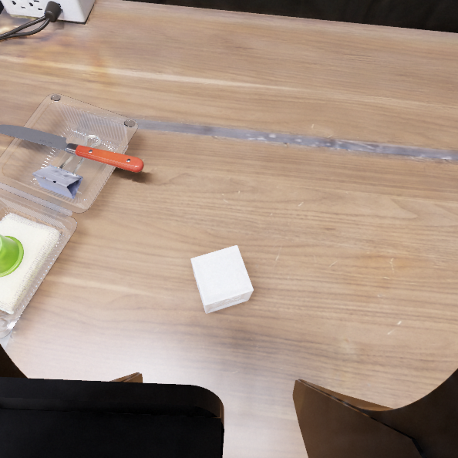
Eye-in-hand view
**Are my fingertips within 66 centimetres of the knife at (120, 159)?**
yes

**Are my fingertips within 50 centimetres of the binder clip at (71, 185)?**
yes

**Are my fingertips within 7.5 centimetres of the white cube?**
no

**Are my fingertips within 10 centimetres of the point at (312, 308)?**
no

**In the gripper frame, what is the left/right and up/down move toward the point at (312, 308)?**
10.8 centimetres to the right, 10.4 centimetres down

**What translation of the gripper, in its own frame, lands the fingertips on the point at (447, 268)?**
27.9 centimetres to the right, 7.3 centimetres down, 23.5 centimetres forward

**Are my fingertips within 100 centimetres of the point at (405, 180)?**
yes

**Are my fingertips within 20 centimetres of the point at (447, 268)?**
no

